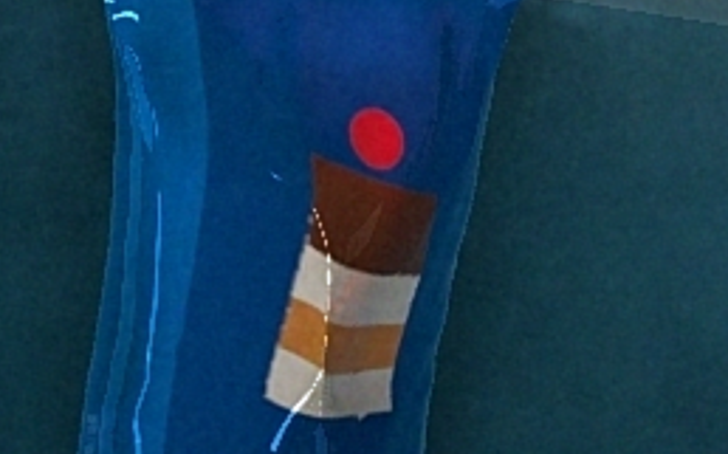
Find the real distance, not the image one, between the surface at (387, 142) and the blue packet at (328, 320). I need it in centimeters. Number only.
2.2
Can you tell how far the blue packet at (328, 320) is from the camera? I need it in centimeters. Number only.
19.1
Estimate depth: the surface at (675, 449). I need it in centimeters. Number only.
24.2
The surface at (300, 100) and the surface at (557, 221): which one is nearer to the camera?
surface at (300, 100)
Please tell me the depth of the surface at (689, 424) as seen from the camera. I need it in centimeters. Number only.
24.1
